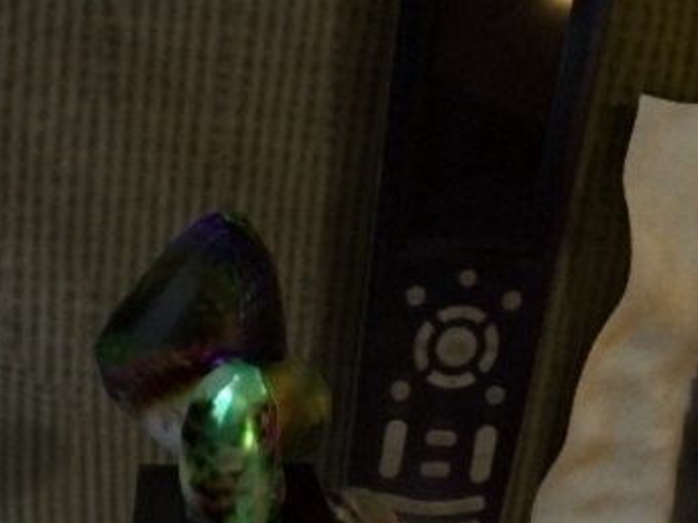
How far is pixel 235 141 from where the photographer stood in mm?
254

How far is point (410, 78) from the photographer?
9.50 inches

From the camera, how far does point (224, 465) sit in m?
0.09

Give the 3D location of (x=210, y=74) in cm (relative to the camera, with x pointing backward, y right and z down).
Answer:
(-24.9, -4.4, -5.8)

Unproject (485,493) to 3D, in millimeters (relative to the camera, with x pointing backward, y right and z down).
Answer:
(-271, 43, 77)

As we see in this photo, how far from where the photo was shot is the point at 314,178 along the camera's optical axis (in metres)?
0.26

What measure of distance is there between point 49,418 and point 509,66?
180 millimetres

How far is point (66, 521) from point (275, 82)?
163 millimetres

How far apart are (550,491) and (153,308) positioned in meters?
0.24

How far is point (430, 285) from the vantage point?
0.25 meters

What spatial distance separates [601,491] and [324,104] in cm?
17.4

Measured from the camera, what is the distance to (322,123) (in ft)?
0.86

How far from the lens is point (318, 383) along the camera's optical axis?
119mm

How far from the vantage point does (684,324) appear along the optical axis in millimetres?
297

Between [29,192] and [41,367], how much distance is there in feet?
0.19

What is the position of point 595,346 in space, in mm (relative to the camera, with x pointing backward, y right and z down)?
(-290, 81, 30)

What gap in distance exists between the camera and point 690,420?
316mm
